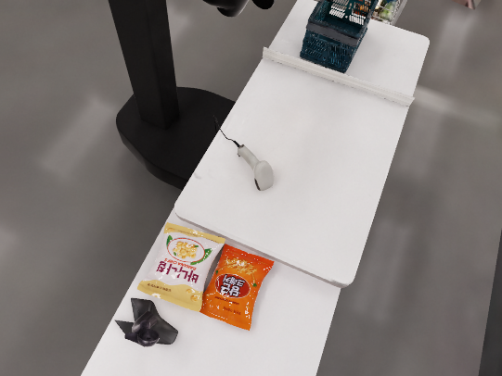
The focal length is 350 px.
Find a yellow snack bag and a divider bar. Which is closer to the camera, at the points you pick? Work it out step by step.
Yellow snack bag: at (183, 271), depth ≈ 99.4 cm
Divider bar: at (383, 91), depth ≈ 132.7 cm
Comparison: 99.4 < 132.7
Answer: yellow snack bag
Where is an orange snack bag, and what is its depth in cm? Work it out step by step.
Location: (228, 304)
Edges: (222, 321), (247, 252)
Size in pixels = √((247 - 222)² + (321 - 252)²) = 73 px
Physical size ≈ 21.6 cm
Distance = focal length · physical size / size in pixels = 350 · 21.6 / 73 = 103.6 cm
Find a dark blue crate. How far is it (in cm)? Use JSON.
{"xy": [336, 37], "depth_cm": 127.9}
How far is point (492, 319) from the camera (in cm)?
177.4
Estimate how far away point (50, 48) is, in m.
2.407
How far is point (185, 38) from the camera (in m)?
2.507
